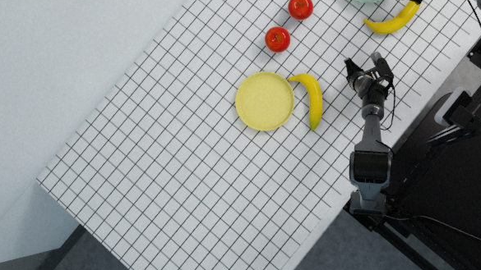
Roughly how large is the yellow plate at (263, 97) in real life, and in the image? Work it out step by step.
True size ≈ 18.3 cm
Edge pixels: (264, 71), (264, 130)
Size in the image = 130 - 71 = 59 px
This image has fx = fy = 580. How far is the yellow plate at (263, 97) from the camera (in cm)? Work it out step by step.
Distance = focal length * true size / size in the image = 580 * 18.3 / 59 = 179.9 cm
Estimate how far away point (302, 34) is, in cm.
181.7
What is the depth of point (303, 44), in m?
1.812
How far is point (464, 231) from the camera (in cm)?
170.3
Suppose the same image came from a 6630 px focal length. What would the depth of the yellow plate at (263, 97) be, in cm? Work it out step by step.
Distance = focal length * true size / size in the image = 6630 * 18.3 / 59 = 2056.4 cm
